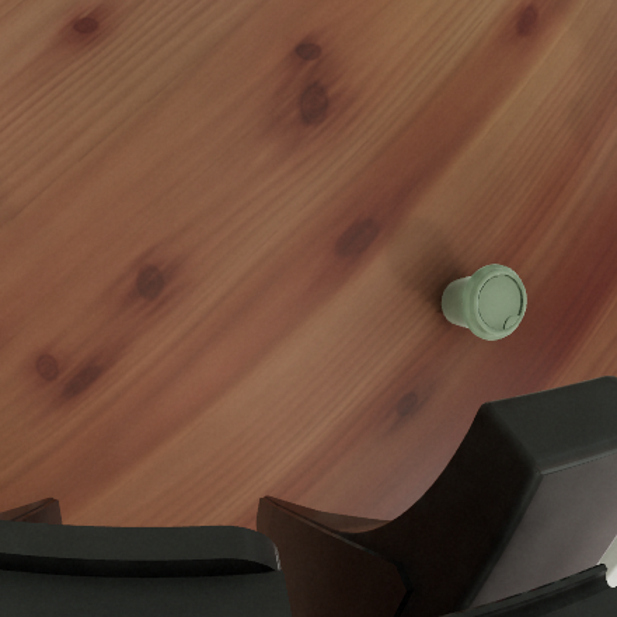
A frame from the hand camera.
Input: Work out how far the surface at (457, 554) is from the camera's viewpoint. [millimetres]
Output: The surface at (457, 554) sits about 61 millimetres away.
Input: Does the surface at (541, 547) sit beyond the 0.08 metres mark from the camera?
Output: no
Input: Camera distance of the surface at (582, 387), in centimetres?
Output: The surface at (582, 387) sits about 5.9 centimetres away.
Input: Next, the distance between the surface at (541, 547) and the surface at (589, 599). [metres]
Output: Just about 0.014 metres.
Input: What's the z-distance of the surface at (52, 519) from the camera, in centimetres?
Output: That's 13.4 centimetres.
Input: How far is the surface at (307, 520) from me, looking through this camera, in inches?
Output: It's 4.5 inches away.
